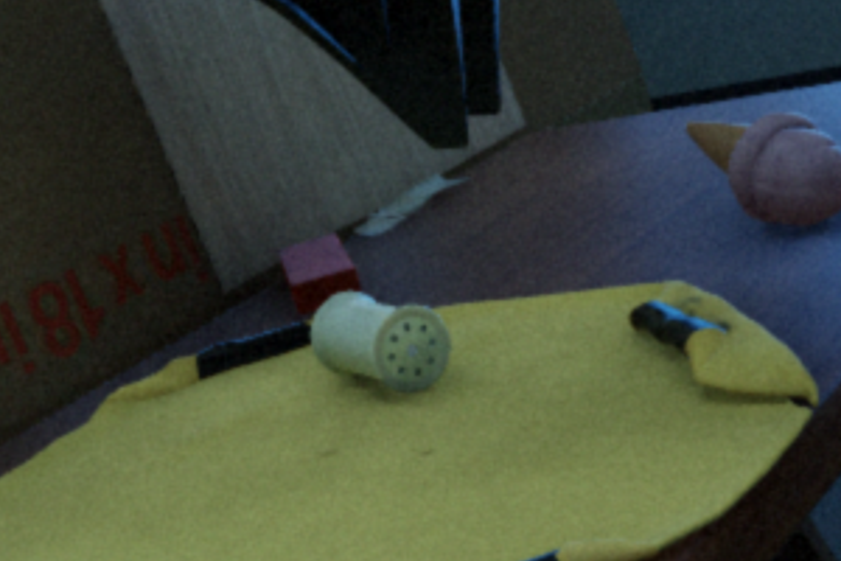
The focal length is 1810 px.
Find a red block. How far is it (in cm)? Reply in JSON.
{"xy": [323, 259], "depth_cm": 79.3}
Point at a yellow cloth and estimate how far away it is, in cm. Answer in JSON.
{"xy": [214, 472], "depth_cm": 57.9}
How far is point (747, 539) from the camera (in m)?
0.44
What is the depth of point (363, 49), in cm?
58.2
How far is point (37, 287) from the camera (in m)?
0.73
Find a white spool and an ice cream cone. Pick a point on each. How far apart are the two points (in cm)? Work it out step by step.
White spool: at (368, 343), depth ≈ 59.9 cm
Ice cream cone: at (817, 180), depth ≈ 65.5 cm
Gap in the image plane ≈ 17.4 cm
Depth gap = 65.5 − 59.9 = 5.6 cm
Straight-line distance = √(gap in the image plane² + depth gap²) = √(17.4² + 5.6²) = 18.3 cm
